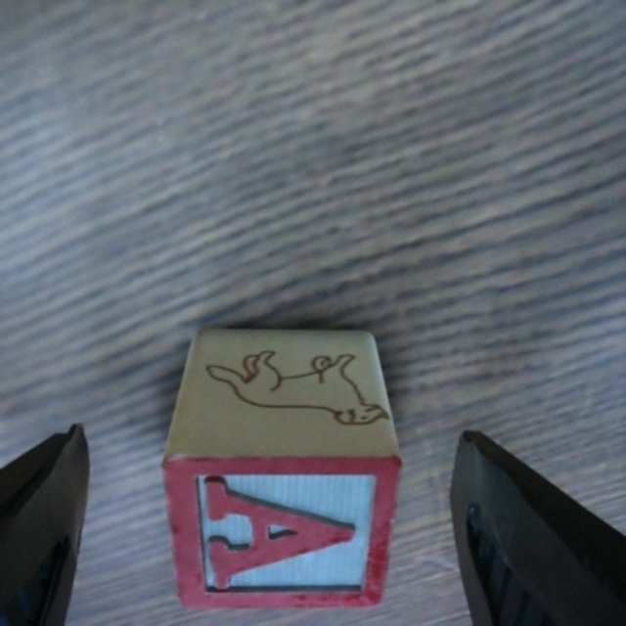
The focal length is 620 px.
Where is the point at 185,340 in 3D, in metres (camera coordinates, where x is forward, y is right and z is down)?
(0.102, -0.021, 0.005)

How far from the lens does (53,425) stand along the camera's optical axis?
11.0cm

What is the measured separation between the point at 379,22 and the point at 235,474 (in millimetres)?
60

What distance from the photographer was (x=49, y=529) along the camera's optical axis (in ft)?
0.267

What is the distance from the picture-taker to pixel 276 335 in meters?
0.100

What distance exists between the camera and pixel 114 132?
3.36 inches

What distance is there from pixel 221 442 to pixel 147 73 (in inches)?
1.92

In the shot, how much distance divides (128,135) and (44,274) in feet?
0.086

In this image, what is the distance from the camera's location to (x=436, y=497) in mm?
122

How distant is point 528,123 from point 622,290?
0.109 ft

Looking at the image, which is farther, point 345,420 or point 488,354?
point 488,354

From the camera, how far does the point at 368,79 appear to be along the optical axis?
3.27 inches

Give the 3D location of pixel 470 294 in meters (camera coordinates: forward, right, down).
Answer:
(0.100, 0.025, -0.003)

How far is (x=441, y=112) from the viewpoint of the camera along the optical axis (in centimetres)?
8.6

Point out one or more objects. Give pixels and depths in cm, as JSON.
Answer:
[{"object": "red topped cube", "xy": [245, 432], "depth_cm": 7.9}]

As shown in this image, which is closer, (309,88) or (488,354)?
(309,88)

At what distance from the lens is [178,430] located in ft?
0.260
